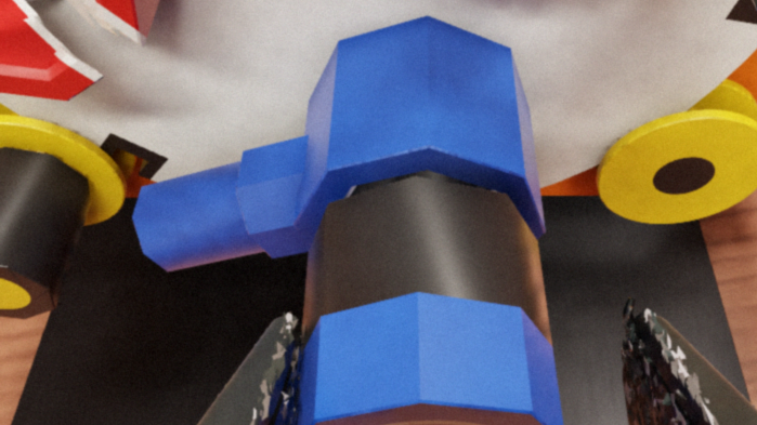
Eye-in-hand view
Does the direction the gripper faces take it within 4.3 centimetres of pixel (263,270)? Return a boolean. False
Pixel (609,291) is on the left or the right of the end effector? right
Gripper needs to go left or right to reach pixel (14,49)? left
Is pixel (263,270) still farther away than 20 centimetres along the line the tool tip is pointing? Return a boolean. False
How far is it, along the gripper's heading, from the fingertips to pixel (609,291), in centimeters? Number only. 6.8
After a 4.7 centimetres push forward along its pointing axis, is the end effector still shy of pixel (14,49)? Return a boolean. False
